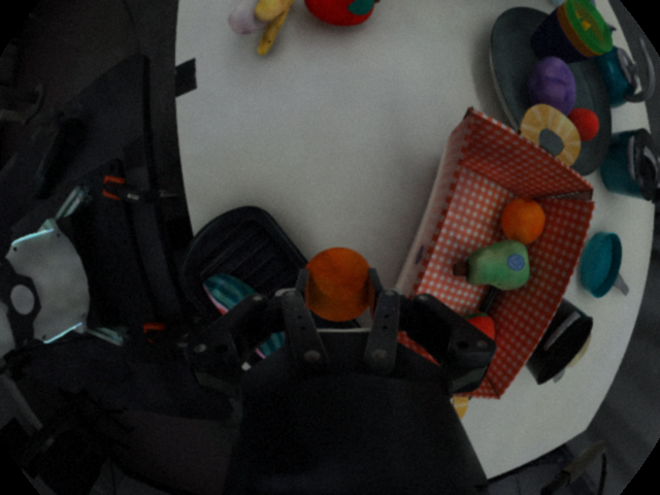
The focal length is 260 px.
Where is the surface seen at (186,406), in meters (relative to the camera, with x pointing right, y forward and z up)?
(-0.251, 0.352, -0.278)

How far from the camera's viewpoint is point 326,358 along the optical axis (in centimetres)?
9.1

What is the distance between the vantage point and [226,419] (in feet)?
1.164

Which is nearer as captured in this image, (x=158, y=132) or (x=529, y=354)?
(x=529, y=354)

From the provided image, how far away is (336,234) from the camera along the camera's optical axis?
11.68 inches

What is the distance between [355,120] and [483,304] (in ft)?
0.894

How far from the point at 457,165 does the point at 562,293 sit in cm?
18.6

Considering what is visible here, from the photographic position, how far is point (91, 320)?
0.269 meters

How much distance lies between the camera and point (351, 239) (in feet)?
0.975

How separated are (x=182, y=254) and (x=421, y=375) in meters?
1.295

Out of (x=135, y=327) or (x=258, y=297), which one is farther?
(x=135, y=327)

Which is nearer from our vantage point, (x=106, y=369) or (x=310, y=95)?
(x=310, y=95)

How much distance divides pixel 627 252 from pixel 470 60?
484 mm

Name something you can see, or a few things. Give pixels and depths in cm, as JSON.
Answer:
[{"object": "green plush toy", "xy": [492, 260], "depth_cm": 23.9}, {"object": "banana plush toy", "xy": [252, 18], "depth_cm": 18.1}, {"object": "plush orange", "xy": [330, 288], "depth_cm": 17.6}]

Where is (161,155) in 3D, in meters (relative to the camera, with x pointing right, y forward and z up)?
(-0.813, 1.032, 0.445)

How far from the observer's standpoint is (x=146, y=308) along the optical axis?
0.296 metres

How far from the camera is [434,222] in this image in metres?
0.202

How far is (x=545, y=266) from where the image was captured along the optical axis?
0.746 ft
